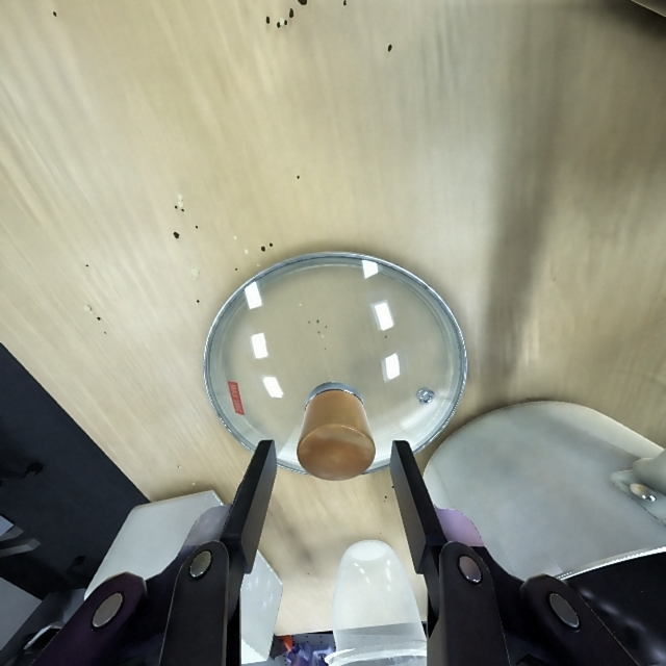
**Question:** distance camera the glass lid @ (x=367, y=384)
**Answer:** 11.3 centimeters

**Question:** distance camera the spot at pixel (x=236, y=564)
**Answer:** 6.1 centimeters

**Question:** distance camera the spot at pixel (x=539, y=526)
**Answer:** 9.5 centimeters

